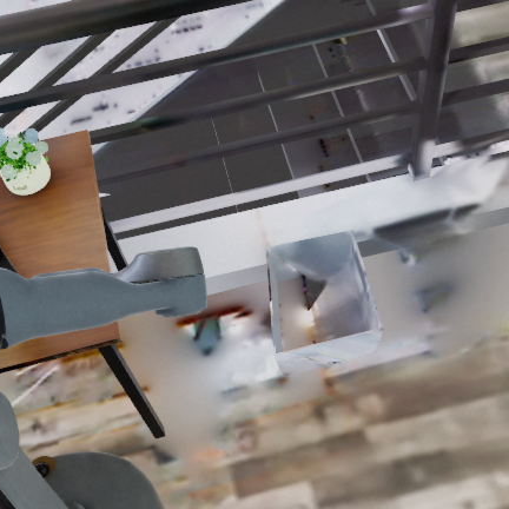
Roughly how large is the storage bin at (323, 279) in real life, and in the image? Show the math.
Actual size ≈ 38.8 cm
Opposite edges: (303, 240), (333, 363)
Size in pixels = √((333 - 303)² + (363 - 240)²) = 127 px
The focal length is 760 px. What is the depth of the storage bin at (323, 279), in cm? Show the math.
Depth = focal length × actual size / size in pixels = 760 × 38.8 / 127 = 232.2 cm
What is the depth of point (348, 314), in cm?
238.8
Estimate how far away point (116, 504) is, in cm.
184.9
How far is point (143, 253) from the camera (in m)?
1.239
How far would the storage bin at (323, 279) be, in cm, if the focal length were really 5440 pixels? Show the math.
Depth = focal length × actual size / size in pixels = 5440 × 38.8 / 127 = 1662.0 cm
